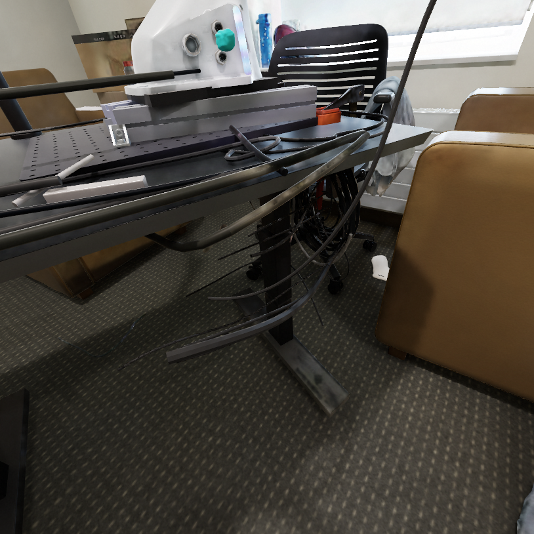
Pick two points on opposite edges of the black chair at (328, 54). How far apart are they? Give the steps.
Real size ~ 45.0 cm
Edge pixels: (272, 50), (387, 60)
Size in the image = sqrt((387 - 272)**2 + (60 - 50)**2) = 115 px
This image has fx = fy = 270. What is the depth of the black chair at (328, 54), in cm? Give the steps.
Depth = focal length * real size / size in the image = 270 * 45.0 / 115 = 105.7 cm
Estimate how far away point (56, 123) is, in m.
1.41
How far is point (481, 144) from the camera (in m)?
0.48
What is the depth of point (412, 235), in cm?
63.7
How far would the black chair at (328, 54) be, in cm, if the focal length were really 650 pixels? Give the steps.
Depth = focal length * real size / size in the image = 650 * 45.0 / 115 = 254.3 cm
